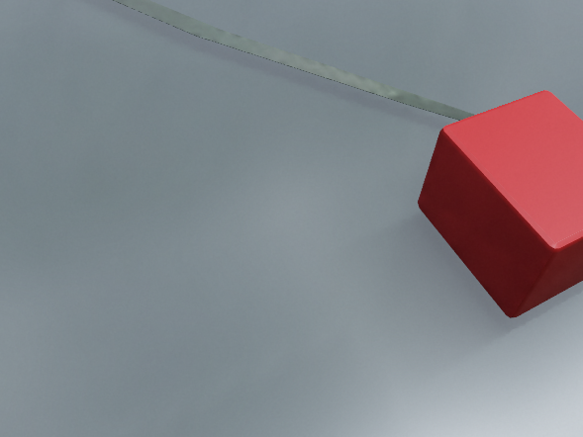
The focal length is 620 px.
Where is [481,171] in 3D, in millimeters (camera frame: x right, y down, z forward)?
(29, -7, 91)

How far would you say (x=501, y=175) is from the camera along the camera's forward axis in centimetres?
9.0

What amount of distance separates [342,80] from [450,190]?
4.5 cm

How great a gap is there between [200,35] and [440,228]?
0.234 ft

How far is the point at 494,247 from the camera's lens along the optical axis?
94 millimetres

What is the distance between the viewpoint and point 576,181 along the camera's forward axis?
0.090 m

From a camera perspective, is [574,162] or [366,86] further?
[366,86]

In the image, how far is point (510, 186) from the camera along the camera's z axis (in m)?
0.089

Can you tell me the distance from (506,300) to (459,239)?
1.2 centimetres

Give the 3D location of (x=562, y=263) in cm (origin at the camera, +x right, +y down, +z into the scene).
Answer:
(4.0, 0.7, 8.8)

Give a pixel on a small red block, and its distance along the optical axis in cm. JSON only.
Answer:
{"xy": [497, 174], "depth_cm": 9.0}

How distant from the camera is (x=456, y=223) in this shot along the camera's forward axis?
0.101m

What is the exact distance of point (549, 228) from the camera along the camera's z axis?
0.084 metres

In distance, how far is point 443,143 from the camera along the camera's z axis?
0.316 feet

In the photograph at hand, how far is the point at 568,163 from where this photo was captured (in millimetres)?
92

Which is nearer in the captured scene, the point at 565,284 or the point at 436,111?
the point at 565,284

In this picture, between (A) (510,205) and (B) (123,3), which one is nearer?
(A) (510,205)
